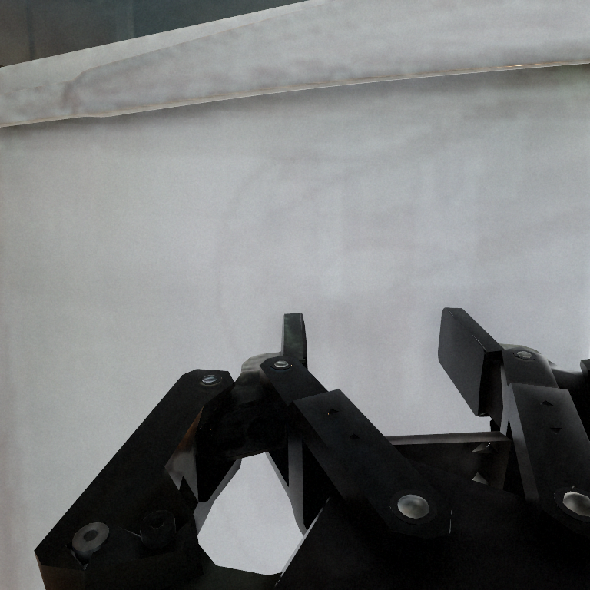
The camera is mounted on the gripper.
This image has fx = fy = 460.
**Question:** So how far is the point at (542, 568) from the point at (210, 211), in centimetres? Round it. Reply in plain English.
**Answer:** Straight line: 21 cm.

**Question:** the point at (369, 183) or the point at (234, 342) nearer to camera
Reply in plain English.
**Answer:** the point at (369, 183)

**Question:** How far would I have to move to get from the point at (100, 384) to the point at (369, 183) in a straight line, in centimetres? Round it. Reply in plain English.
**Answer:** Estimated: 22 cm.

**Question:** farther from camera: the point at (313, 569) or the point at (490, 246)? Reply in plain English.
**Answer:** It would be the point at (490, 246).

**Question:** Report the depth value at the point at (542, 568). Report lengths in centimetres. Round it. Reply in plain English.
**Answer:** It's 7 cm away.

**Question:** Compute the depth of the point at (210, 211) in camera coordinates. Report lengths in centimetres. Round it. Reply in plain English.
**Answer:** I'd say 24 cm.

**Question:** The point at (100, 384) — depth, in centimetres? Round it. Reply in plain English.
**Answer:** Around 30 cm.

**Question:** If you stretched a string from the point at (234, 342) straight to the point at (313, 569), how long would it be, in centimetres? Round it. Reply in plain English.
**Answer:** Roughly 19 cm.

